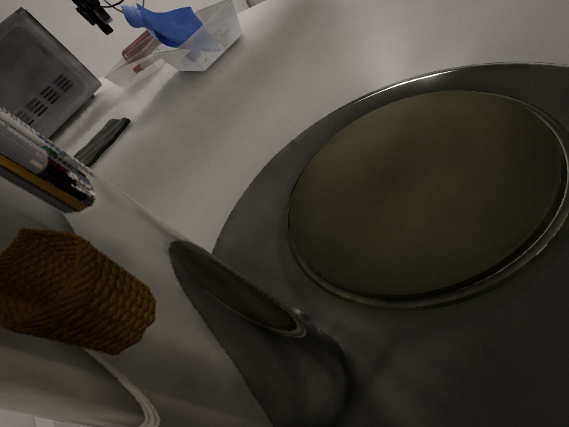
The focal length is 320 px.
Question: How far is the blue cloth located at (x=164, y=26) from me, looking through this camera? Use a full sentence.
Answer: The image puts the blue cloth located at (x=164, y=26) at a depth of 50.5 cm.

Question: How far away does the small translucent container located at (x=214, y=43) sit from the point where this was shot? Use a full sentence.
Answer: From where the picture was taken, the small translucent container located at (x=214, y=43) is about 47.9 cm away.

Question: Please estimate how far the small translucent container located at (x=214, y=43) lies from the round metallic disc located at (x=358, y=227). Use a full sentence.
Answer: Taking depth into account, the small translucent container located at (x=214, y=43) and the round metallic disc located at (x=358, y=227) are 44.6 cm apart.

